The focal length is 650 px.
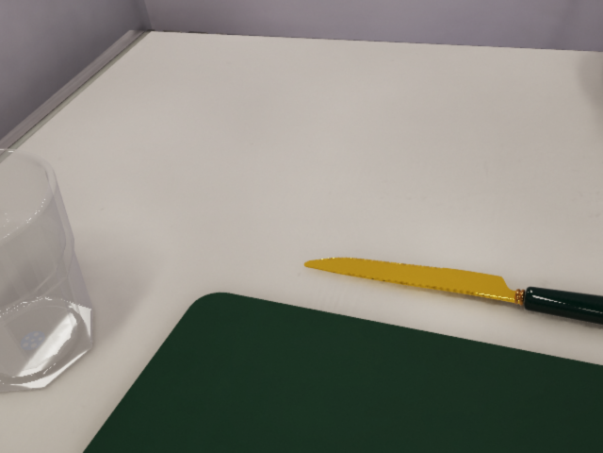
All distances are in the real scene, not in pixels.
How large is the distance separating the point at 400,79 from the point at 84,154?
9.59 inches

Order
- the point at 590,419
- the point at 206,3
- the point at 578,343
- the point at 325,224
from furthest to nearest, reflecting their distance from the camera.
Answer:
the point at 206,3 → the point at 325,224 → the point at 578,343 → the point at 590,419

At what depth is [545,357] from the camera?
289 mm

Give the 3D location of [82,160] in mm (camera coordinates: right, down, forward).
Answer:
(-155, -46, 467)

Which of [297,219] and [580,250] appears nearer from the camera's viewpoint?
[580,250]

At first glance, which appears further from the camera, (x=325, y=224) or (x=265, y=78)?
(x=265, y=78)

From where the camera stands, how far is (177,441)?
0.269m

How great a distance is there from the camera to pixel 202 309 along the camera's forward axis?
1.096 feet

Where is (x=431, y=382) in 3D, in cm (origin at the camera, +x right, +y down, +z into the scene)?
(5.6, 6.8, 28.3)

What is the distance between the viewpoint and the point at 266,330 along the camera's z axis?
317 millimetres

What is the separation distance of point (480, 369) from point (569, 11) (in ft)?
1.318

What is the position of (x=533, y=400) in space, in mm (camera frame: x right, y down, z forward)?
(97, 72, 270)

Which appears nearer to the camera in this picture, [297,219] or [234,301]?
[234,301]

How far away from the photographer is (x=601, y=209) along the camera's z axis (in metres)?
0.367

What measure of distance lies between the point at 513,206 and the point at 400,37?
306mm

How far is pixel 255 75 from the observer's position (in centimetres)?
53.9

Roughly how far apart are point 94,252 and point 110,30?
34.4 cm

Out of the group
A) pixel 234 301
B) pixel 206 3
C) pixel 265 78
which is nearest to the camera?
pixel 234 301

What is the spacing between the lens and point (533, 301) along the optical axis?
1.013ft

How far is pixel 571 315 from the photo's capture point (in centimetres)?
30.4

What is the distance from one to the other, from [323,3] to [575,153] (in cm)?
31.9

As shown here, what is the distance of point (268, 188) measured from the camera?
41.8cm

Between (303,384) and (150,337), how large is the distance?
9.0cm
